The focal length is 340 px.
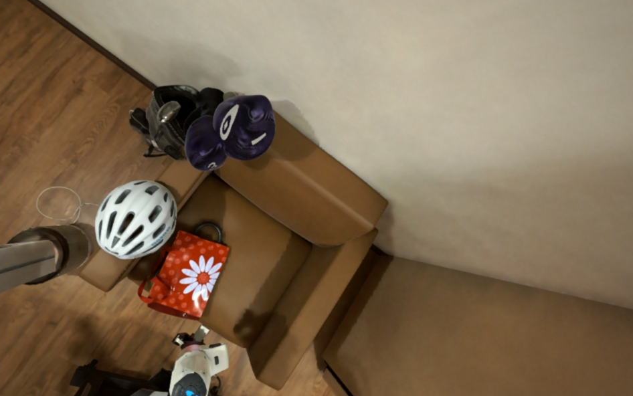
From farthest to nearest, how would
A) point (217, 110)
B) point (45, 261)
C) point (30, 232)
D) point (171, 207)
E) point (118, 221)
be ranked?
point (30, 232) > point (45, 261) > point (171, 207) > point (118, 221) > point (217, 110)

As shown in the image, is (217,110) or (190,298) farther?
(190,298)

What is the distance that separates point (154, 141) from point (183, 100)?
347mm

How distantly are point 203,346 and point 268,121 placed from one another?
59.6 cm

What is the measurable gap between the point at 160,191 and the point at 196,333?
0.448 meters

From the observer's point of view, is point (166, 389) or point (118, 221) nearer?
point (166, 389)

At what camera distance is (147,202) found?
3.208 ft

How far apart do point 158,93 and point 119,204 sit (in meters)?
0.343

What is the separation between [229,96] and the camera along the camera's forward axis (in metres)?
1.009

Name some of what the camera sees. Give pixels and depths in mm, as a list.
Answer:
- white helmet (136, 193): 973 mm
- golf club (204, 142): 792 mm
- red bag (196, 271): 1277 mm

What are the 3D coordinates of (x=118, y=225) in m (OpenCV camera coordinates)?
(-0.555, 0.075, 0.946)

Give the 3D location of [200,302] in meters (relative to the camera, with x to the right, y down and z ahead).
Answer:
(-0.439, 0.392, 1.275)

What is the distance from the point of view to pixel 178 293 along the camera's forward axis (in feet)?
4.096

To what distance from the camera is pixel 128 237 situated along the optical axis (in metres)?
0.958

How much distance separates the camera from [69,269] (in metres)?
1.442

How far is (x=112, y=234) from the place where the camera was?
3.109 feet

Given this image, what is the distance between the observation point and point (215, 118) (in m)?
0.831

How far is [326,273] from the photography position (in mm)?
1246
